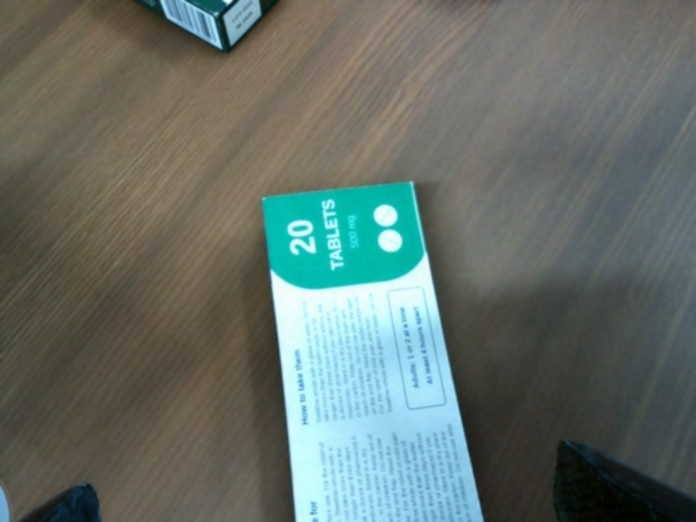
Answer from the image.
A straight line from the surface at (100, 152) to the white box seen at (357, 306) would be 5in long.
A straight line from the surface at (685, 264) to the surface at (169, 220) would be 7in long.
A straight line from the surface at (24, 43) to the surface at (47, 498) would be 7in long.
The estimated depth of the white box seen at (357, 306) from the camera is 7in.
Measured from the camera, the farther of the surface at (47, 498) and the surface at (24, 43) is the surface at (24, 43).
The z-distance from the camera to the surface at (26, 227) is 8in.
